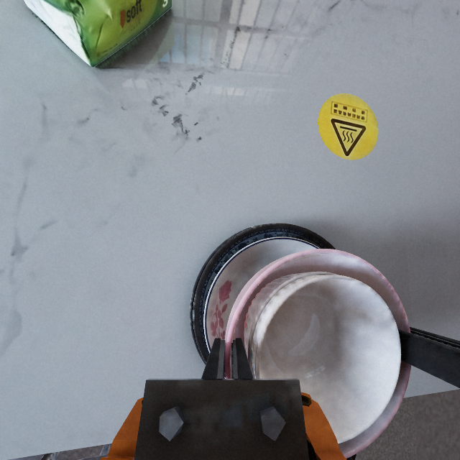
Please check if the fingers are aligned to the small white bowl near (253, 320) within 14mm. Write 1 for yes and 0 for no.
0
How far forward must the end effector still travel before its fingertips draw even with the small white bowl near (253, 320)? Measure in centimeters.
I'd say 0.5cm.
